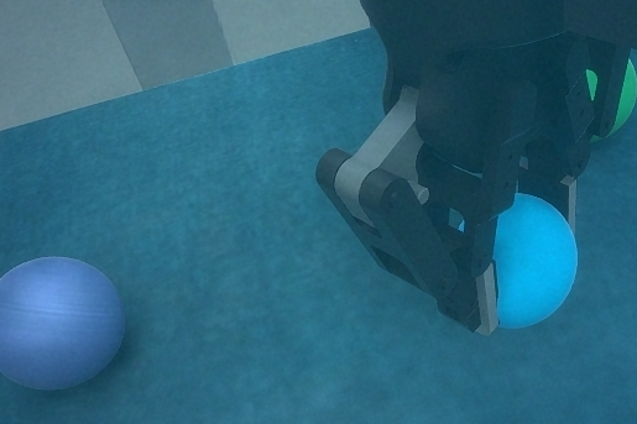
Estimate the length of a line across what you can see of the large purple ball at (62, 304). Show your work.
Real size ~ 6.2 cm
Edges: (62, 257), (62, 389)
Apparent size = 389 - 257 = 132 px
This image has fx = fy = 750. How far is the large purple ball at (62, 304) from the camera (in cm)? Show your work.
Depth = focal length * real size / apparent size = 750 * 6.2 / 132 = 35.2 cm
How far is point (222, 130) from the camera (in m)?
0.507
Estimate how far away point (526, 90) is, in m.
0.209
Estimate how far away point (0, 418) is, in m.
0.368
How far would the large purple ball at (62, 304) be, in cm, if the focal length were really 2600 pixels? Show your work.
Depth = focal length * real size / apparent size = 2600 * 6.2 / 132 = 122.1 cm
